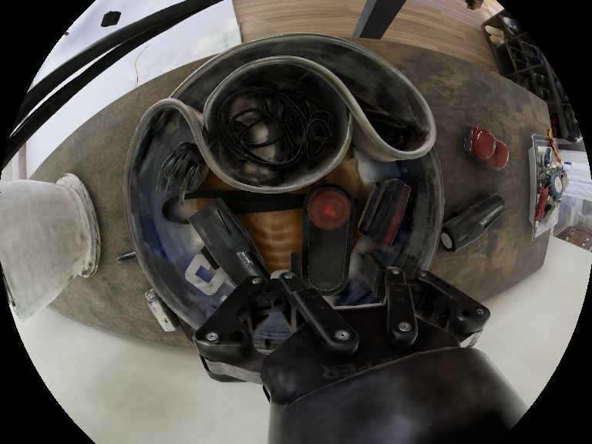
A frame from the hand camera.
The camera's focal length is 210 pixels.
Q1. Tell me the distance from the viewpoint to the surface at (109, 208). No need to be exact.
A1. approx. 19cm

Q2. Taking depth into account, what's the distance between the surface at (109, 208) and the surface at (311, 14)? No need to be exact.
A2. approx. 126cm

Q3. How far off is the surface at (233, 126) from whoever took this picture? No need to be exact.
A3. approx. 15cm

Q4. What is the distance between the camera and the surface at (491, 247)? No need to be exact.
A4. approx. 20cm

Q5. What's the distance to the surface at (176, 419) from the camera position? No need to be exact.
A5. approx. 13cm

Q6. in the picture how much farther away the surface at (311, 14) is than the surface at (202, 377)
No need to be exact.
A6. approx. 50cm

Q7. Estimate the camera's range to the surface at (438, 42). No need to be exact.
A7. approx. 70cm

